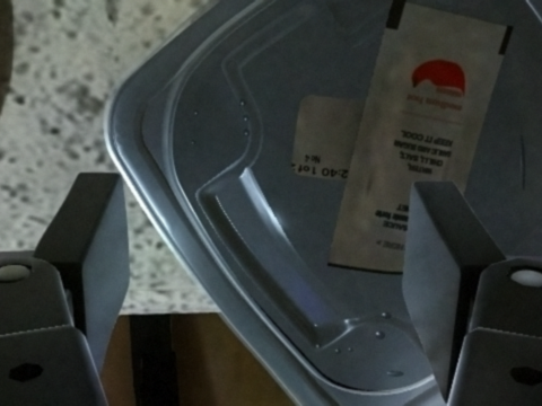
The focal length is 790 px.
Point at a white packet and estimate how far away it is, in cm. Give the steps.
Location: (399, 130)
Endpoints: (384, 273), (453, 11)
Span in pixels = √((453 − 384)² + (273 − 11)²) = 271 px
Physical span ≈ 8.3 cm
Distance = focal length × physical span ÷ span in pixels = 790 × 8.3 ÷ 271 = 24.2 cm
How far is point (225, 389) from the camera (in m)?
1.264
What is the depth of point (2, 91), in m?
0.295
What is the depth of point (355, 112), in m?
0.243
